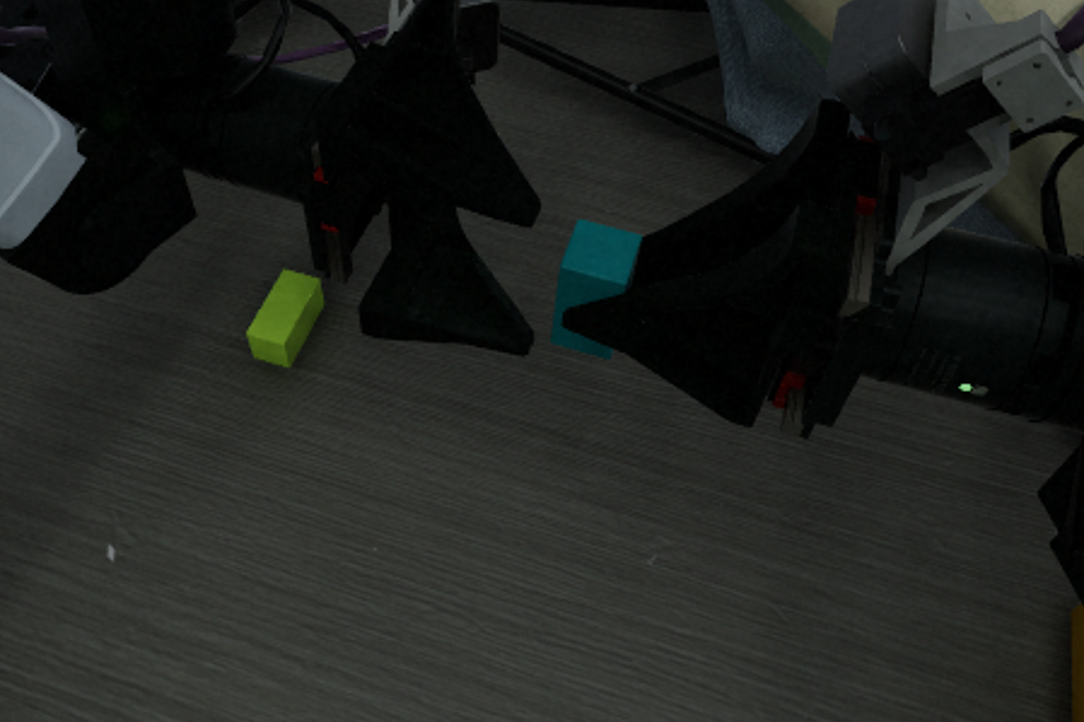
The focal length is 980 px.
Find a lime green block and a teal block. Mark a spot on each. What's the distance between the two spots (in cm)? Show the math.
Lime green block: pixel (300, 300), depth ≈ 57.8 cm
Teal block: pixel (595, 278), depth ≈ 36.4 cm
Gap across the image ≈ 14.8 cm
Depth gap = 57.8 − 36.4 = 21.4 cm
Total distance = √(gap across the image² + depth gap²) = √(14.8² + 21.4²) = 26.0 cm
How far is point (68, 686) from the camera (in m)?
0.47
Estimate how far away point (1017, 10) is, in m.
0.45
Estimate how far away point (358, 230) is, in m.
0.46
